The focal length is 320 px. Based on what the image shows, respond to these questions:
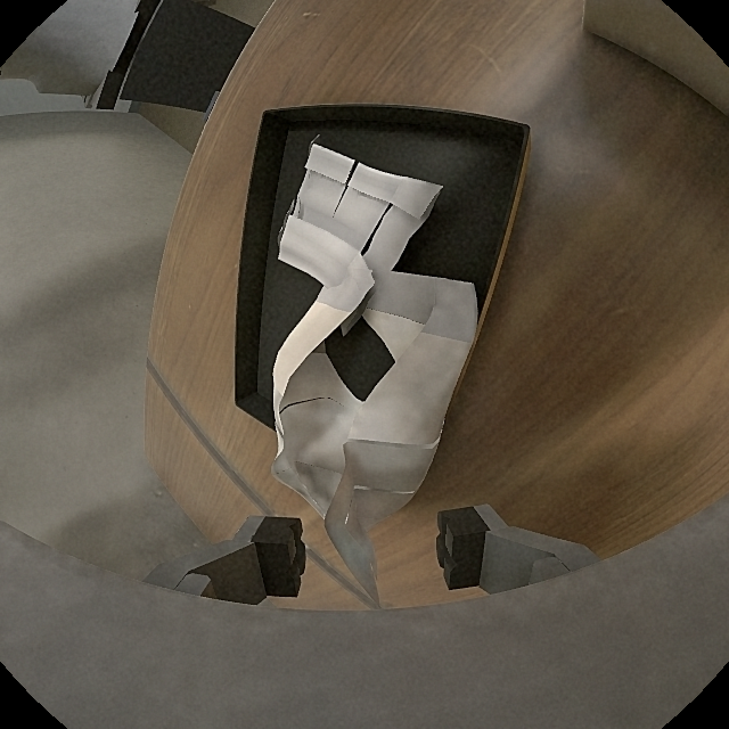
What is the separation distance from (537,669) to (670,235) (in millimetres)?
131

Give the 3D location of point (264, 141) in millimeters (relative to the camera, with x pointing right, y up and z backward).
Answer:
(-46, 103, -120)

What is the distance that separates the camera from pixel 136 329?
538 mm

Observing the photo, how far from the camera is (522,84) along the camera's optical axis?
7.9 cm

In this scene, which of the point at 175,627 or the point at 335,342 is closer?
the point at 175,627

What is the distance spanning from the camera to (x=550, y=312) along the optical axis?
10.6 cm

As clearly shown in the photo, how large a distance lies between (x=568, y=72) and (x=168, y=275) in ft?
0.909

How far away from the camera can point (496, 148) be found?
0.304 feet

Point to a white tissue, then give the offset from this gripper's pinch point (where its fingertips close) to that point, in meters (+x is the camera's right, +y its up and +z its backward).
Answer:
(425, 374), offset (0.016, 0.047, -0.005)

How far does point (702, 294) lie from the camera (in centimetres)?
7.1

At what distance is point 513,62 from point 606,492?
187mm

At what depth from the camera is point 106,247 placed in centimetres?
61.5

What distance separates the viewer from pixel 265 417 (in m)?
0.178

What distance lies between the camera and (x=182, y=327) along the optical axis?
224 millimetres

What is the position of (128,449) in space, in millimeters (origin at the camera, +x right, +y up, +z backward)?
(-364, -131, -395)

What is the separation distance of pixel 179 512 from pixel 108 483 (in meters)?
0.116

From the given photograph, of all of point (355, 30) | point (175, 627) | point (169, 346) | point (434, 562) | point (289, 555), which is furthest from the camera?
point (169, 346)

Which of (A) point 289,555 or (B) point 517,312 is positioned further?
(B) point 517,312
